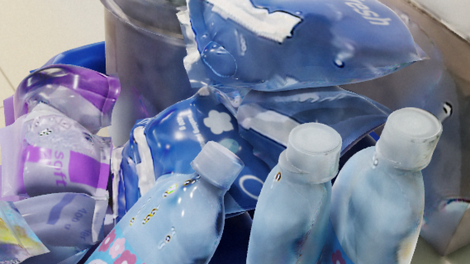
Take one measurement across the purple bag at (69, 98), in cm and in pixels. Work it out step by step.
Actual size ≈ 9.7 cm
Opposite edges: (15, 92), (114, 103)
Size in the image = √((114 − 15)² + (103 − 92)²) = 100 px
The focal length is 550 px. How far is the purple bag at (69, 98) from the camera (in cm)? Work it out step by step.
Depth = focal length × actual size ÷ size in the image = 550 × 9.7 ÷ 100 = 53.4 cm
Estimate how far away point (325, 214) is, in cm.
33.9
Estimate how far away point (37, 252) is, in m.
0.356
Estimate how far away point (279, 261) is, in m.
0.331
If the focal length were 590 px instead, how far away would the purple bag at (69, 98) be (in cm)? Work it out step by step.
Depth = focal length × actual size ÷ size in the image = 590 × 9.7 ÷ 100 = 57.2 cm
